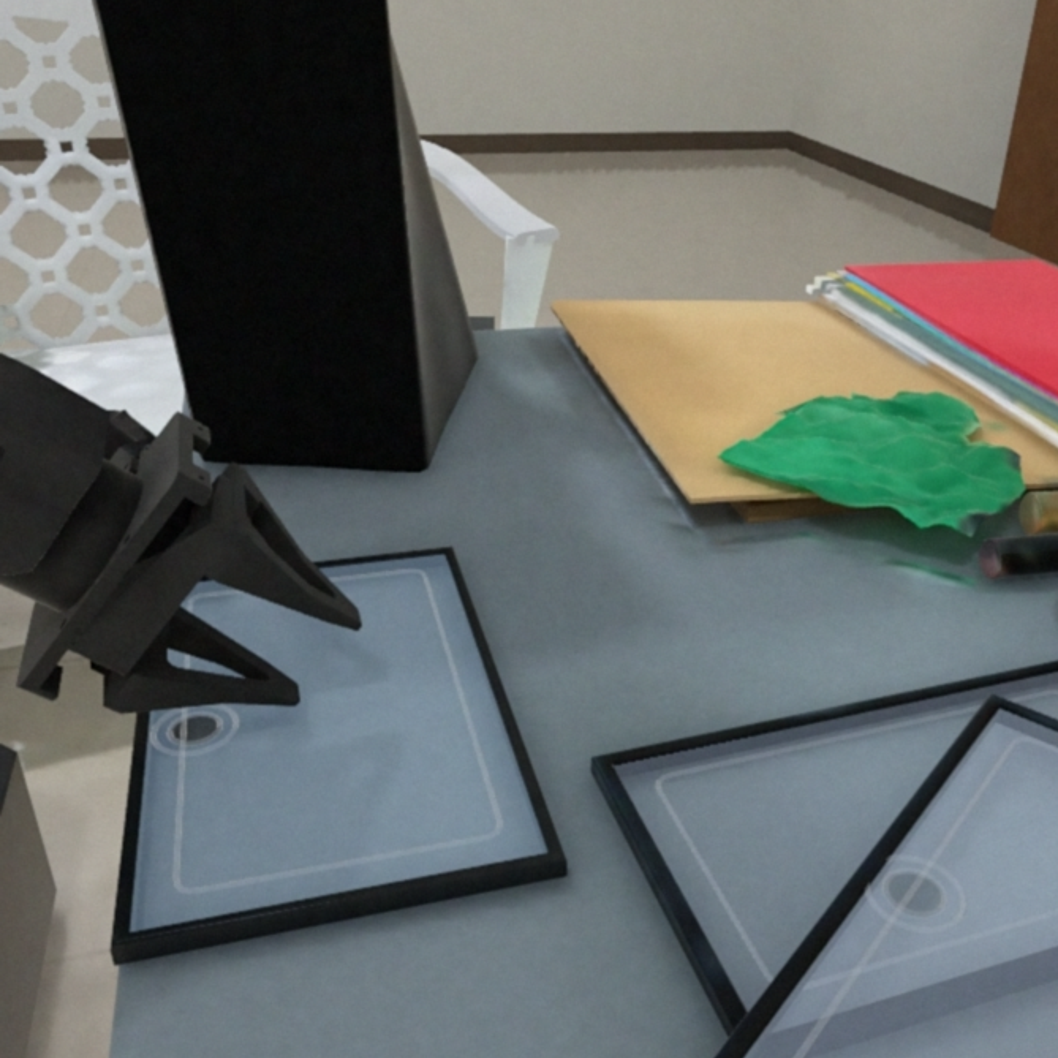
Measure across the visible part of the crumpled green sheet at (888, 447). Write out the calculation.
Actual size ~ 15.0 cm
Edge pixels: (782, 417), (1024, 486)
Size in the image = sqrt((1024 - 782)**2 + (486 - 417)**2) = 252 px
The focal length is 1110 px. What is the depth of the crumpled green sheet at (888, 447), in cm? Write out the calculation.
Depth = focal length * actual size / size in the image = 1110 * 15.0 / 252 = 66.1 cm
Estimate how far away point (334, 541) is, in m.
0.610
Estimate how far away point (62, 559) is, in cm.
38.1
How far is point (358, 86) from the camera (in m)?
0.576
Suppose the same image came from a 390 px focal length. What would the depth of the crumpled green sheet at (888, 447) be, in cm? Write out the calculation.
Depth = focal length * actual size / size in the image = 390 * 15.0 / 252 = 23.2 cm
